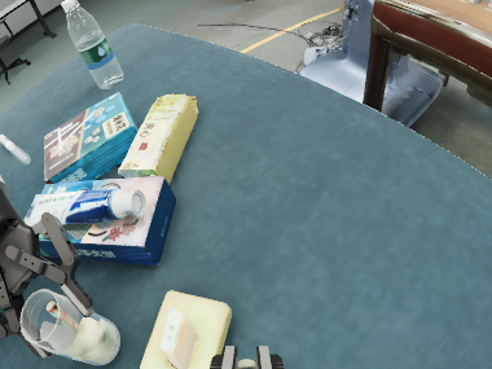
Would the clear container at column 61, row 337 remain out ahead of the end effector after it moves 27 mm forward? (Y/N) Y
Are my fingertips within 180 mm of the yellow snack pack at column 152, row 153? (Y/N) N
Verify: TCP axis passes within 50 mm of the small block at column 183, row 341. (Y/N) N
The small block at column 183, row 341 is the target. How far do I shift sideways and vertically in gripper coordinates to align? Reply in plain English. In gripper coordinates, pointing the fingers straight at the small block at column 183, row 341 calls for a shift of 57 mm to the left and 33 mm down.
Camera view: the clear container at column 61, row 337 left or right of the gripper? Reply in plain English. The clear container at column 61, row 337 is positioned to the gripper's left.
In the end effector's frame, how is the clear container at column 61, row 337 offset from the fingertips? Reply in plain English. In the end effector's own frame, reaching the clear container at column 61, row 337 takes a move of 162 mm to the left, 24 mm down and 68 mm forward.
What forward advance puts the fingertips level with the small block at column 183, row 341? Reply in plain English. The forward offset of the small block at column 183, row 341 from the gripper's fingertips along the gripper's pointing direction is 101 mm.
